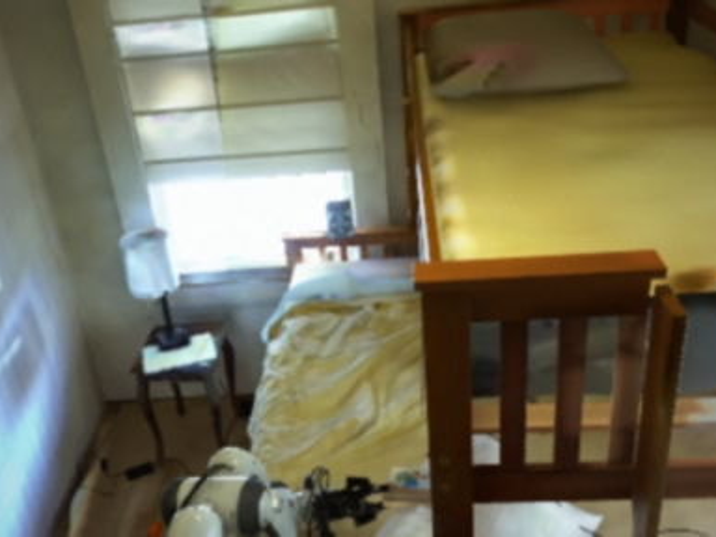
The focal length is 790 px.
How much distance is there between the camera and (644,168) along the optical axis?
6.123 feet

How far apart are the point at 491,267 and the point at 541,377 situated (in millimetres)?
380

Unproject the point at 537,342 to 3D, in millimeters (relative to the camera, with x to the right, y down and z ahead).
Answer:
(324, 133, 1445)

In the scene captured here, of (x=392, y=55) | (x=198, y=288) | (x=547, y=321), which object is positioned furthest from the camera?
(x=198, y=288)

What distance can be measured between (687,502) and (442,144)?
113.9 centimetres

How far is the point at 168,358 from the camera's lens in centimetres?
342.1

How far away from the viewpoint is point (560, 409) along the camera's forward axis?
131.3 centimetres

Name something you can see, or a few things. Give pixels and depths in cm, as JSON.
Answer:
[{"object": "bedside table", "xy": [157, 358], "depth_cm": 342.8}, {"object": "bedside lamp", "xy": [144, 278], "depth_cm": 330.0}, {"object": "pillow", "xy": [450, 56], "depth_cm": 247.2}]

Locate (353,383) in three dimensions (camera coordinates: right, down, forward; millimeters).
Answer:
(-16, 383, 2650)

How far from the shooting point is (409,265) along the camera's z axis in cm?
341.5

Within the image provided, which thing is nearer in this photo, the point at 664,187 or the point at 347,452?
the point at 664,187

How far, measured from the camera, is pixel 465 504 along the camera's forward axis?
1396 mm

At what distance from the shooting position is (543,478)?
137.1 cm

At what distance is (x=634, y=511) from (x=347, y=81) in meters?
2.263

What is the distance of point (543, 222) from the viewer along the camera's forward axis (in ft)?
5.412

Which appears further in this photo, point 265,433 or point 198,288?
point 198,288

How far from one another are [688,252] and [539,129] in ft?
2.405

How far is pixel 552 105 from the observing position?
233.5 centimetres
